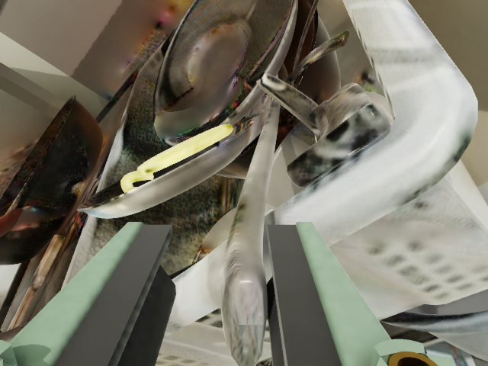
<question>What direction, left or right, puts the gripper in line with the yellow handled utensil at 179,153?</question>
<answer>Left.</answer>
<question>How much lateral travel brings the tool tip in line with the spot at pixel 364,129? A rough figure will do.</question>
<answer>Should be 5 centimeters to the right.</answer>
<question>How far must I translate sideways so my jaws align with the metal utensil at 291,97? A rough figure will do.</question>
<answer>Roughly 4 centimeters to the right for the metal utensil at 291,97.</answer>
<question>Move the jaws to point at the spot at pixel 313,162: how far each way? A rough figure will do.</question>
<answer>You'd go 3 centimeters to the right and 2 centimeters up.</answer>
<question>What distance along the pointing axis separates the jaws from the metal utensil at 291,97? A rough figure will do.</question>
<answer>Roughly 20 centimeters.</answer>
<question>Which way to the spot at pixel 193,241 from the tool tip, left or right?</question>
<answer>I'm going with left.</answer>
